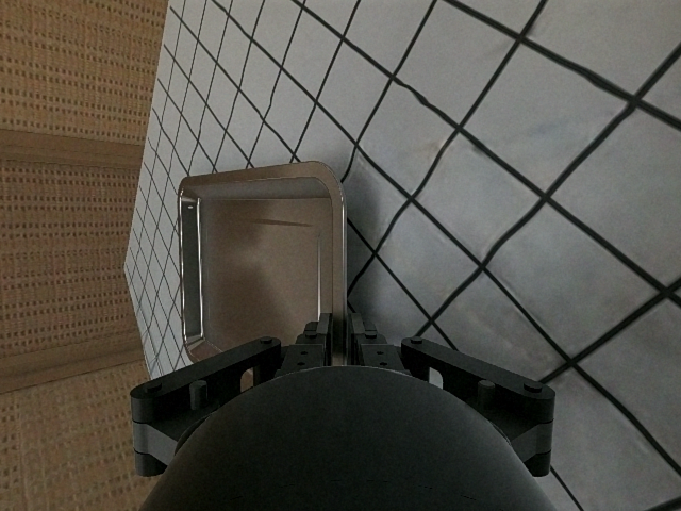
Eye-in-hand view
<question>What's the distance between the spot at pixel column 59, row 293 and the spot at pixel column 529, row 238 in mm? Leave out the unit.</question>
<answer>1002</answer>
<question>Judging from the image, how far is the spot at pixel column 292, row 26 from the spot at pixel column 276, row 100 in mm? Leave out the unit.</question>
<answer>47</answer>
<question>Find the real distance, not the image one, between the spot at pixel column 626, row 244 and the spot at pixel column 494, row 210. [mm] Leave out the unit.</question>
<answer>45</answer>
